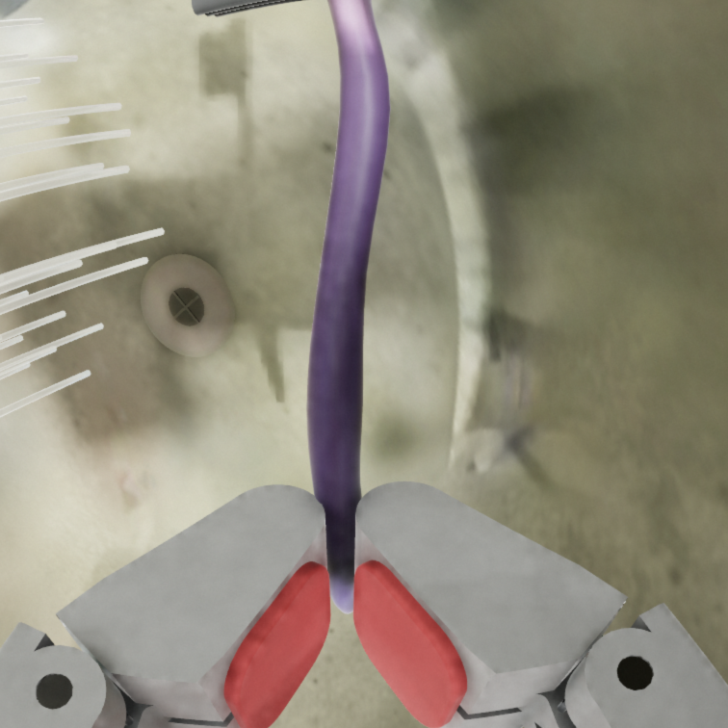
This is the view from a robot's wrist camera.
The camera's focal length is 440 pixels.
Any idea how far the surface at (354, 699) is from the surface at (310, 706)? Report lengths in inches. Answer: About 1.2in, straight-line.
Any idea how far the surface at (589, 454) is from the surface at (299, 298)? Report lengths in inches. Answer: About 6.1in, straight-line.
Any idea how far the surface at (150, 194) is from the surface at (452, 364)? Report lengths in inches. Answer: About 7.1in, straight-line.
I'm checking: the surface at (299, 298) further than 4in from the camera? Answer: yep
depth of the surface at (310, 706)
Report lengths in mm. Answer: The depth is 199mm.
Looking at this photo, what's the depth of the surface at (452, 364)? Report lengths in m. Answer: Maybe 0.193m.
